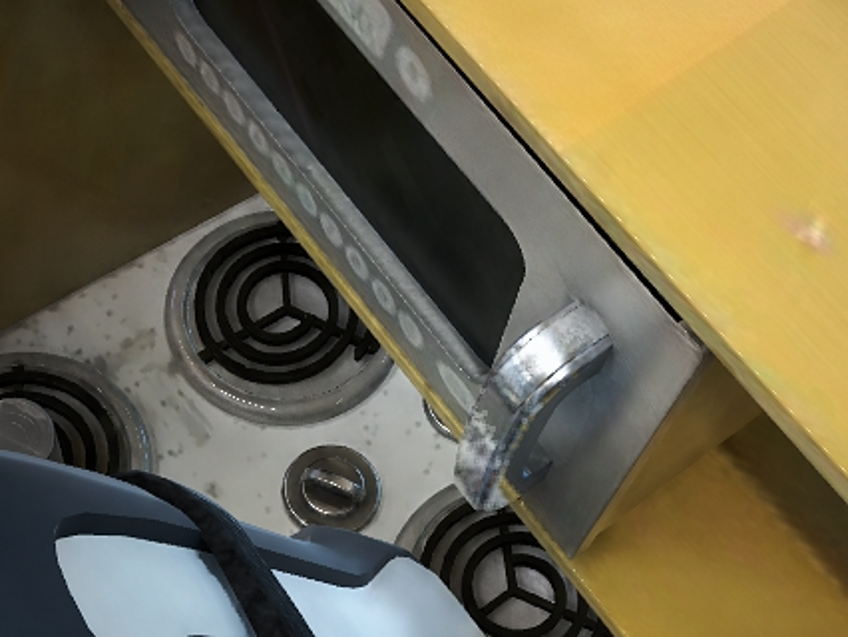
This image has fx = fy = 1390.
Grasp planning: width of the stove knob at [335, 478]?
I'd estimate 1.4 in.

